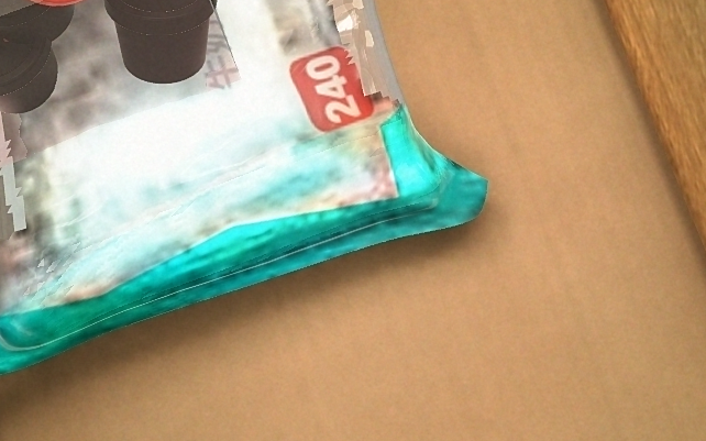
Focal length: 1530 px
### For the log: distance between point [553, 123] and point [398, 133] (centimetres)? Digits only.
7.6

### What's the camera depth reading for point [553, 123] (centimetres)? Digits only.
53.1

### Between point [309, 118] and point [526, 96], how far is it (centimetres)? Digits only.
10.1

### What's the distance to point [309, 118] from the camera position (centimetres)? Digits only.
46.5

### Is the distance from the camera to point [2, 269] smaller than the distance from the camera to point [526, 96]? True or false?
True

